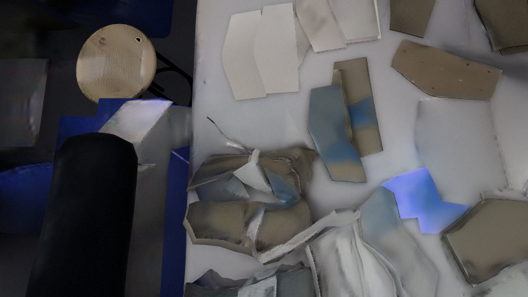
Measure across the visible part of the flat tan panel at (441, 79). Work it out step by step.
Physical size ≈ 9.1 cm
Opposite edges: (436, 96), (451, 53)
Size in pixels = √((451 − 436)² + (96 − 53)²) = 46 px
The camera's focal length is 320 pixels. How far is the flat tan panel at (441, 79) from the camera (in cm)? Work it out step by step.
Depth = focal length × physical size ÷ size in pixels = 320 × 9.1 ÷ 46 = 63.3 cm
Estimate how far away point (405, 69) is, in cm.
62.6
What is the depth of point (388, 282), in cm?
55.1
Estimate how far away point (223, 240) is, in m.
0.53
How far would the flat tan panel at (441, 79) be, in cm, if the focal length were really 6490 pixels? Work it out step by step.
Depth = focal length × physical size ÷ size in pixels = 6490 × 9.1 ÷ 46 = 1283.9 cm
